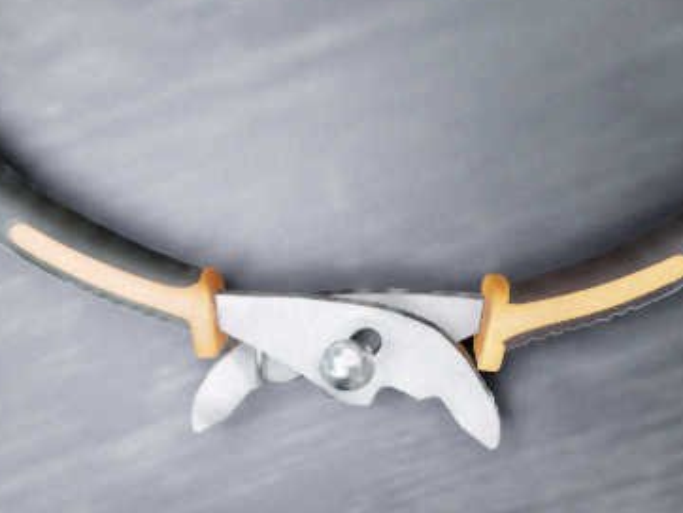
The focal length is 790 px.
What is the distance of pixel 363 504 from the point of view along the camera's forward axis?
0.202 metres

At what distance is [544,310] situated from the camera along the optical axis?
167 millimetres

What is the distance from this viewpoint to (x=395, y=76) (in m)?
0.173

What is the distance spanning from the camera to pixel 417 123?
17.5 centimetres

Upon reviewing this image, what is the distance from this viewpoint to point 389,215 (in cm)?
18.1

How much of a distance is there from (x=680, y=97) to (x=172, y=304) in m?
0.118

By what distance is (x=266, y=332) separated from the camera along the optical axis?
0.582 ft

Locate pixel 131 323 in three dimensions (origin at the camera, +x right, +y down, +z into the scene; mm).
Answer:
(-50, 17, 193)

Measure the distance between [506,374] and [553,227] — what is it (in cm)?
3.8

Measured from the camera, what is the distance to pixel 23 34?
177mm

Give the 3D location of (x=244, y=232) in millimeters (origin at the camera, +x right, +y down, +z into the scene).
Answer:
(-22, -5, 185)

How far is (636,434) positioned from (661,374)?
0.057 ft

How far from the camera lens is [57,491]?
207mm

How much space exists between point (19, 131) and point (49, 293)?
3.7cm

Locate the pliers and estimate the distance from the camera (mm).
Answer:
(274,330), 177 mm
